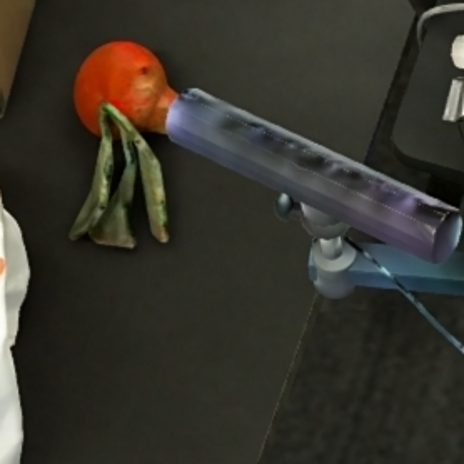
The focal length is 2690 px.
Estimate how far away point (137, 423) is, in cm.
214.7
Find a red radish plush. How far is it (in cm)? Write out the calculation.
Location: (110, 97)
Edge pixels: (115, 245), (129, 41)
Span in pixels = √((129 - 115)² + (245 - 41)²) = 204 px
Physical span ≈ 17.1 cm
Depth = focal length × physical span / span in pixels = 2690 × 17.1 / 204 = 225.5 cm
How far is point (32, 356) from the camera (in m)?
2.174
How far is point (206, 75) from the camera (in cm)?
230.1
